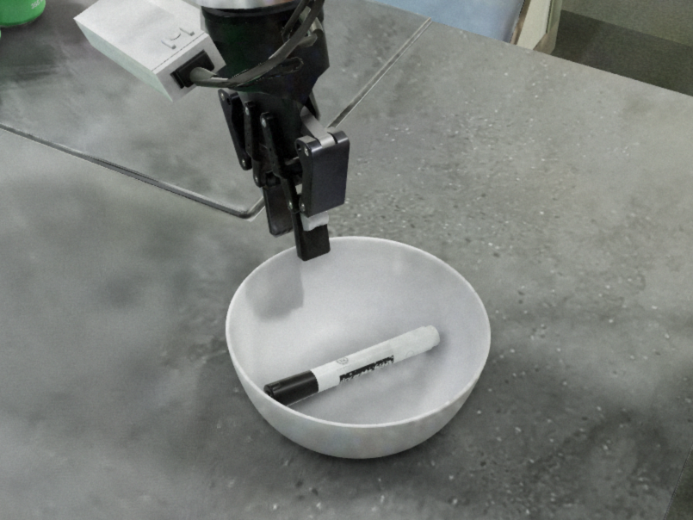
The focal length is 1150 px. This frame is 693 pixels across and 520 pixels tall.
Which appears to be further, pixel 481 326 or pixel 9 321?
pixel 9 321

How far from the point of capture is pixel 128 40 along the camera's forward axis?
653 mm

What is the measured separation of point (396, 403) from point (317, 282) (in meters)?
0.106

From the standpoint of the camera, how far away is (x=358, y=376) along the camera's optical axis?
79.0cm

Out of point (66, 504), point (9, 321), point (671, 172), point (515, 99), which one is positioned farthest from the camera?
point (515, 99)

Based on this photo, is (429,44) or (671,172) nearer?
(671,172)

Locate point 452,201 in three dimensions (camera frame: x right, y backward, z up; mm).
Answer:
(87, -945, 48)

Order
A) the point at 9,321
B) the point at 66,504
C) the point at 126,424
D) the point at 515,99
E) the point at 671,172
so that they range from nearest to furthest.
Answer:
1. the point at 66,504
2. the point at 126,424
3. the point at 9,321
4. the point at 671,172
5. the point at 515,99

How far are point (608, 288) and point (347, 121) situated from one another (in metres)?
0.287

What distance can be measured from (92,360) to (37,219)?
0.532 ft

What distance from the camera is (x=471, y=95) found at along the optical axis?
1.059 m

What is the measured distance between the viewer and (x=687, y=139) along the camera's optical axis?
3.344 feet

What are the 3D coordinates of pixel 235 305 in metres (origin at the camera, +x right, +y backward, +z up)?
(-0.073, -0.756, -0.030)

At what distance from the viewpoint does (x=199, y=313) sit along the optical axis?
2.757ft

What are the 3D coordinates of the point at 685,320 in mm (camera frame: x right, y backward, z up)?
(252, -852, -45)

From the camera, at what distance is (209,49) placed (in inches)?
24.39

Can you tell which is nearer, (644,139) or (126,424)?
(126,424)

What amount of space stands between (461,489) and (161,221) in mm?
336

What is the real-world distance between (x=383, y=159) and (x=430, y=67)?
0.153 meters

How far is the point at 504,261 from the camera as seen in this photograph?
2.931ft

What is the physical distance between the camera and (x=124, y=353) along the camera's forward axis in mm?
809

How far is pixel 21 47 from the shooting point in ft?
3.580

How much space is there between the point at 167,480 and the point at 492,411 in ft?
0.731
